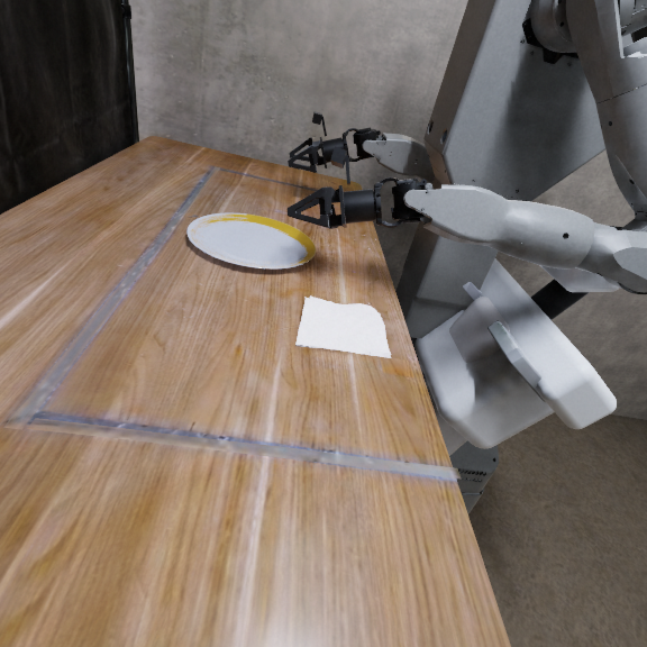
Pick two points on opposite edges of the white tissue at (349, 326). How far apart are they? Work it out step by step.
True span ~ 14.3 cm
Edges: (301, 320), (385, 331)
Apparent span = sqrt((385 - 301)**2 + (331 - 320)**2) = 85 px
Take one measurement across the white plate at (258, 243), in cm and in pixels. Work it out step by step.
True span ~ 26.0 cm
Edges: (187, 228), (315, 253)
Apparent span = sqrt((315 - 187)**2 + (253 - 228)**2) = 130 px
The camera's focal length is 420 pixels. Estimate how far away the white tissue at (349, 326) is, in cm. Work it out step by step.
Distance = focal length * true span / apparent span = 420 * 14.3 / 85 = 70.7 cm
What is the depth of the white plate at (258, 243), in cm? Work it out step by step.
Distance = focal length * true span / apparent span = 420 * 26.0 / 130 = 84.0 cm
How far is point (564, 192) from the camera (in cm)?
159.8
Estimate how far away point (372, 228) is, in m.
1.151
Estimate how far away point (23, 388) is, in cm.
44.8
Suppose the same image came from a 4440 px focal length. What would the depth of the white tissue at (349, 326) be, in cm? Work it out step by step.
Distance = focal length * true span / apparent span = 4440 * 14.3 / 85 = 747.0 cm
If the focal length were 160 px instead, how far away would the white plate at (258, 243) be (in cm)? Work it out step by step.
Distance = focal length * true span / apparent span = 160 * 26.0 / 130 = 32.0 cm
